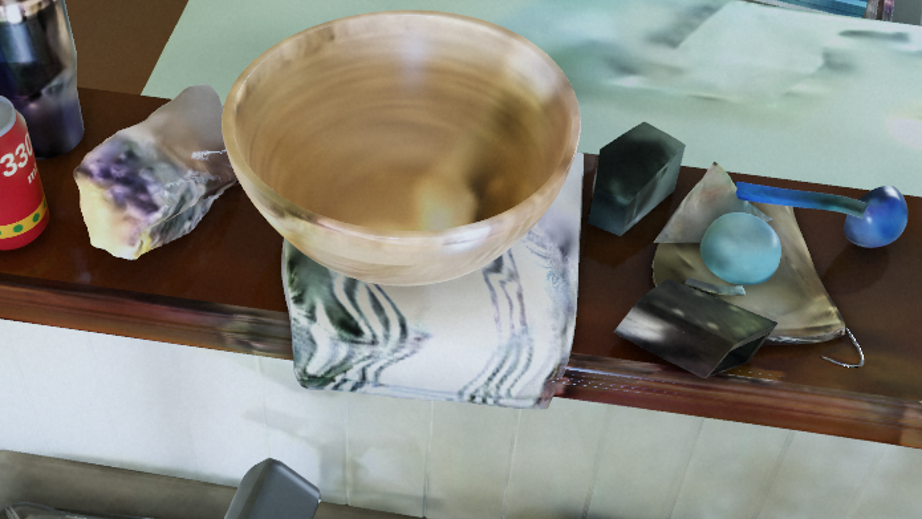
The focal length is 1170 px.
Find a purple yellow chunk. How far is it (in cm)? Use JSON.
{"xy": [135, 207], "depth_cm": 92.6}
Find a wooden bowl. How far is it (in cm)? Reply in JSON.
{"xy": [385, 177], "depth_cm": 103.6}
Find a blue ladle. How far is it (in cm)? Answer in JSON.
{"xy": [877, 210], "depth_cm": 98.4}
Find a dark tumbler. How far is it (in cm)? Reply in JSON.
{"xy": [0, 27], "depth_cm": 93.4}
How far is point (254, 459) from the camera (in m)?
1.216
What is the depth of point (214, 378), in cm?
112.4
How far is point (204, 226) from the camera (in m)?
1.002
